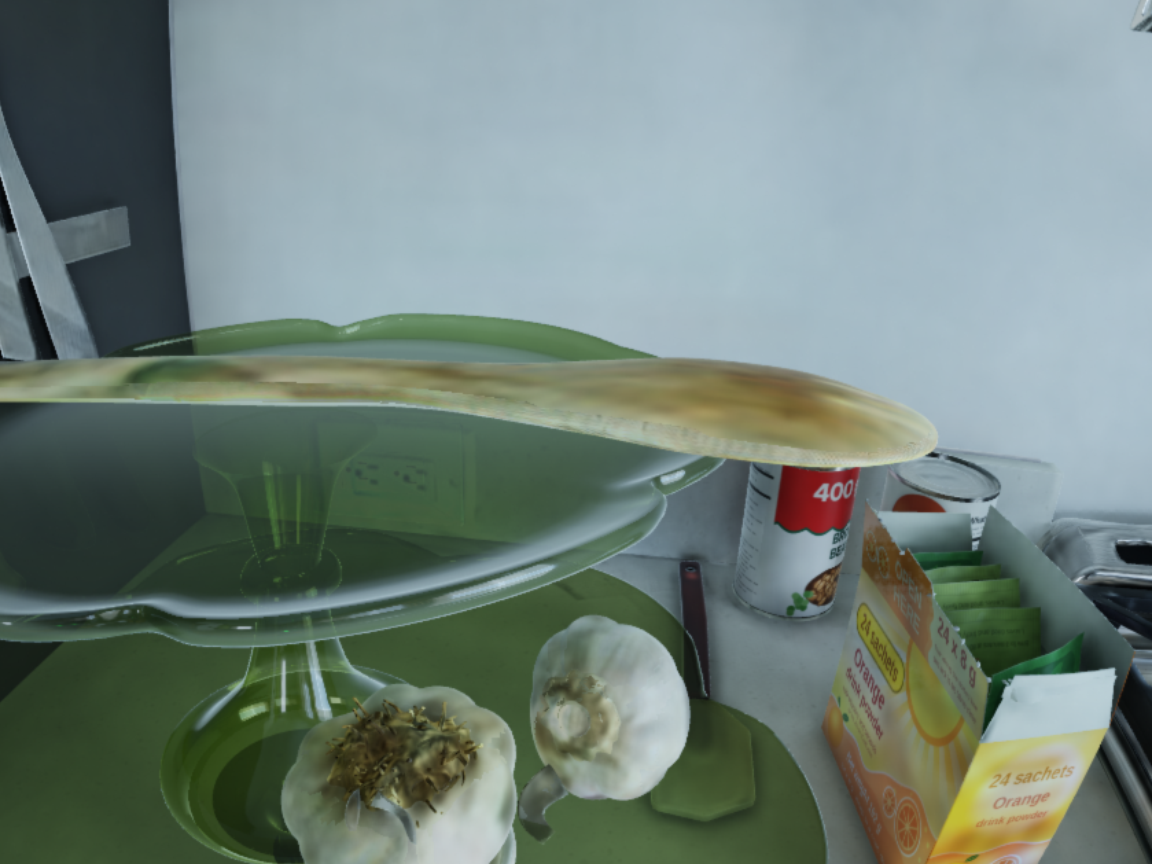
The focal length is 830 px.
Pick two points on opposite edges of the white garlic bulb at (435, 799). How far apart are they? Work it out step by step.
Physical size ≈ 5.0 cm
Endpoints: (297, 756), (511, 824)
Size in pixels = √((511 − 297)² + (824 − 756)²) = 225 px
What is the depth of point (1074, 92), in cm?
40.8
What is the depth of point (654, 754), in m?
0.220
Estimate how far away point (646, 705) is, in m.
0.220
